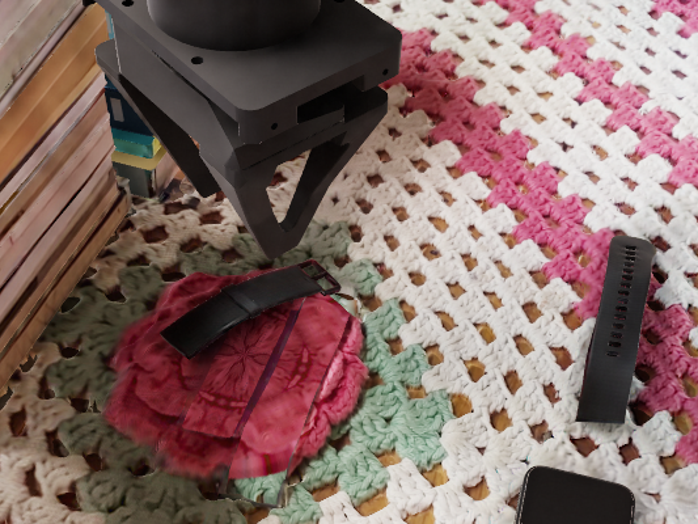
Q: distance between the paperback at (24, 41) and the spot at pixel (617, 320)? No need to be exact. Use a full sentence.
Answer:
The actual distance between the paperback at (24, 41) and the spot at pixel (617, 320) is close to 27 centimeters.
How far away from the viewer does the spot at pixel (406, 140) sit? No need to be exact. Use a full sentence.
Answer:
From the lens, the spot at pixel (406, 140) is about 56 centimeters away.
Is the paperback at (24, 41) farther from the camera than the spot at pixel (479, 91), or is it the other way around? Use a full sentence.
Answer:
When the paperback at (24, 41) and the spot at pixel (479, 91) are compared by camera distance, the farther is the spot at pixel (479, 91).
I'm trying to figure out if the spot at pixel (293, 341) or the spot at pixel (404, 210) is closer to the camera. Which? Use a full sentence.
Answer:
The spot at pixel (293, 341) and the spot at pixel (404, 210) differ in depth, and the closer of them is the spot at pixel (293, 341).
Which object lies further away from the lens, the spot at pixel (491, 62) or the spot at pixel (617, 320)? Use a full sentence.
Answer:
Looking at the spot at pixel (491, 62) and the spot at pixel (617, 320), the one further back is the spot at pixel (491, 62).
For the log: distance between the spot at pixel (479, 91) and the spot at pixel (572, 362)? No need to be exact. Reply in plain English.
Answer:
Straight-line distance, the spot at pixel (479, 91) to the spot at pixel (572, 362): 19 centimeters.
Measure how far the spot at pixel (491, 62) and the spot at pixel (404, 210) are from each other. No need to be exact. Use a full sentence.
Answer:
The spot at pixel (404, 210) lies at a distance from the spot at pixel (491, 62) of about 14 centimeters.
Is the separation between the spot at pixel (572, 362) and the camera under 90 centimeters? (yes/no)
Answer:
Yes.
